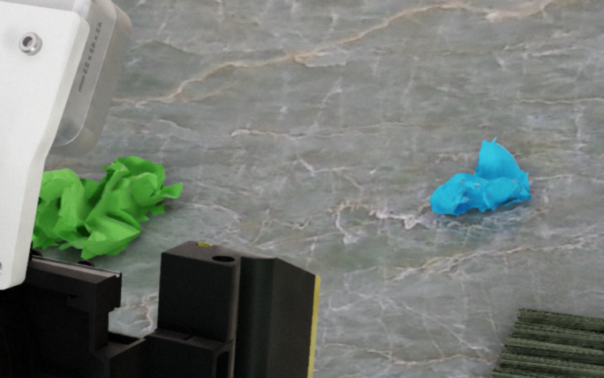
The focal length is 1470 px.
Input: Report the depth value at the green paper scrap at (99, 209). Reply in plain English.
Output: From the viewpoint of this photo, the green paper scrap at (99, 209) is 594 mm away.
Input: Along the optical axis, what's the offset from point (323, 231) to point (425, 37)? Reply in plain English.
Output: The distance from the camera to point (425, 37) exceeds that to point (323, 231) by 114 mm.
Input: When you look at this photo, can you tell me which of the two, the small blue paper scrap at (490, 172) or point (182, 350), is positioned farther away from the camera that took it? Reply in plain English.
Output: Comparing how far the small blue paper scrap at (490, 172) and point (182, 350) are from the camera, the farther is the small blue paper scrap at (490, 172).
